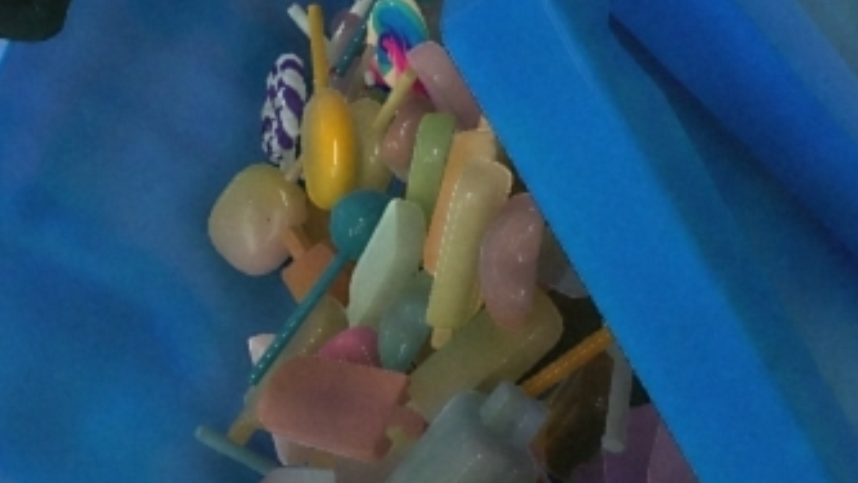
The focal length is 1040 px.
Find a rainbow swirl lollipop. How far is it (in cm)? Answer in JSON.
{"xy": [389, 16], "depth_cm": 20.2}
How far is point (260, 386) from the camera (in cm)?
19.6
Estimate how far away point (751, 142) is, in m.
0.13
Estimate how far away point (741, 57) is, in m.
0.12
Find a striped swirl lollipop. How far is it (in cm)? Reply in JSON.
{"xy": [276, 132], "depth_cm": 23.4}
